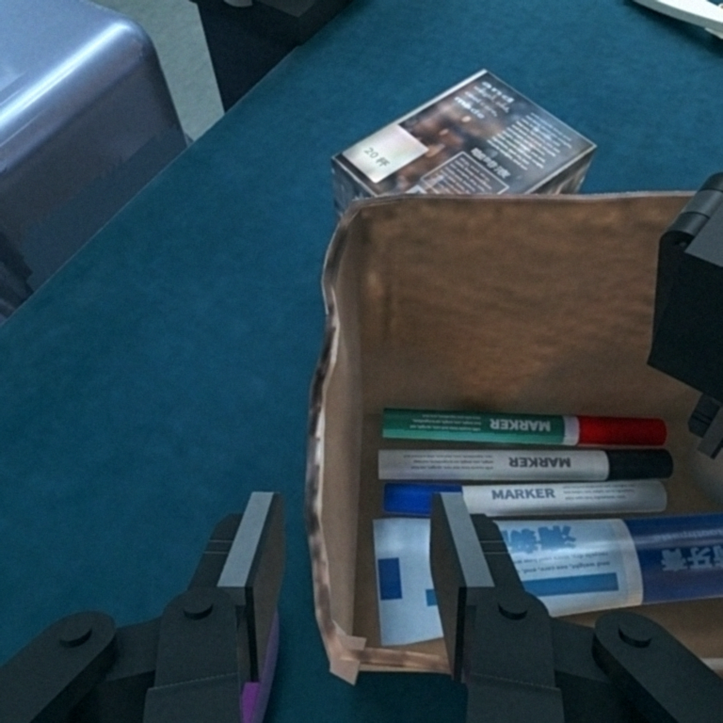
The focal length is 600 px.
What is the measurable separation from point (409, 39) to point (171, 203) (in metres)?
0.241

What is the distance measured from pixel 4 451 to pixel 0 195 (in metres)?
0.196

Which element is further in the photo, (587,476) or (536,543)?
(587,476)

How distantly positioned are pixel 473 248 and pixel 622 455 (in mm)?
151

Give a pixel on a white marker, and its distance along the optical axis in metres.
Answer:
(435,459), 0.296 metres

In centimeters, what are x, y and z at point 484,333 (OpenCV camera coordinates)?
(5.2, -1.2, 25.4)

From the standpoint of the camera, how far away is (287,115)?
0.444 meters

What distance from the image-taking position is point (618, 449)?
299 mm

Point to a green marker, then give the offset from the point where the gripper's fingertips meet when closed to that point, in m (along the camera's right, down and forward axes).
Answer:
[560, 434], offset (0.101, -0.005, 0.160)

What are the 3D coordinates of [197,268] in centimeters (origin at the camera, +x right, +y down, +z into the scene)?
(-10.3, -5.8, 37.7)

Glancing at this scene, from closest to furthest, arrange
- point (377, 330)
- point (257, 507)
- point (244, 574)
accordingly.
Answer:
point (244, 574) → point (257, 507) → point (377, 330)

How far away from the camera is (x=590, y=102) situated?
44.7cm

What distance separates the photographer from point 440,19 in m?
0.498

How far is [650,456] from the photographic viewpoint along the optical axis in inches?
11.59

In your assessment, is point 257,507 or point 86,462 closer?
point 257,507

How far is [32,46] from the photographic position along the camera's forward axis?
43.9 centimetres

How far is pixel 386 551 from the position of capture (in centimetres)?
28.6

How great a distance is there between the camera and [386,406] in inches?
12.44
